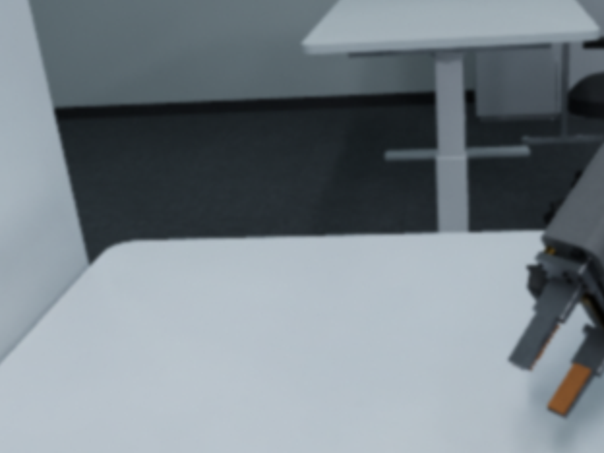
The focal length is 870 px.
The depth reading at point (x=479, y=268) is 0.971 m.
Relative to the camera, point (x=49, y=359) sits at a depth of 0.874 m.
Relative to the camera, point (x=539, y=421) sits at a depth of 0.688 m.
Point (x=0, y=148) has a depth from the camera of 0.900 m.
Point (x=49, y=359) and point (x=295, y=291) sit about 0.264 m from each other.
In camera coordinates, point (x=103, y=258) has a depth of 1.106 m.
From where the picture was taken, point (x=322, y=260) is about 1.034 m away.
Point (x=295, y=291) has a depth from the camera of 0.963 m.
